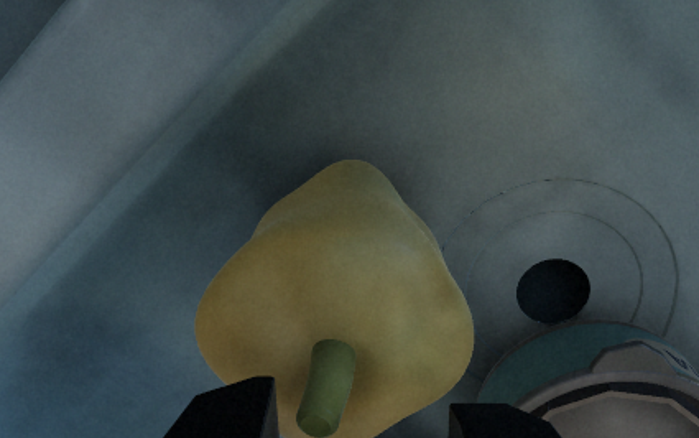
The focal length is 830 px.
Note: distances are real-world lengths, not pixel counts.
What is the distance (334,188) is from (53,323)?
0.080 meters

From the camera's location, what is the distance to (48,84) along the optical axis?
5.18 inches

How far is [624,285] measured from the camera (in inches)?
7.91

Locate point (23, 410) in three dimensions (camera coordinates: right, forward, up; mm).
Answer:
(-72, 188, -43)

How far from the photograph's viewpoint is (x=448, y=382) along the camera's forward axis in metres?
0.146

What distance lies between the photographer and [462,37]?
180mm

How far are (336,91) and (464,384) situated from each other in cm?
8.2

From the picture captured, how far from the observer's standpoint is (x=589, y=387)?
0.178m

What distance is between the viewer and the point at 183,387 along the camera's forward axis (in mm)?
214

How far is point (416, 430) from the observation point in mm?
218

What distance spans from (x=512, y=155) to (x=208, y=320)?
82 mm

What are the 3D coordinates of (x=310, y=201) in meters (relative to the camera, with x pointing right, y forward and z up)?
(-0.007, 0.162, 0.003)

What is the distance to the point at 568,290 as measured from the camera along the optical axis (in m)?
0.228

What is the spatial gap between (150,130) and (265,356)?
0.041 metres
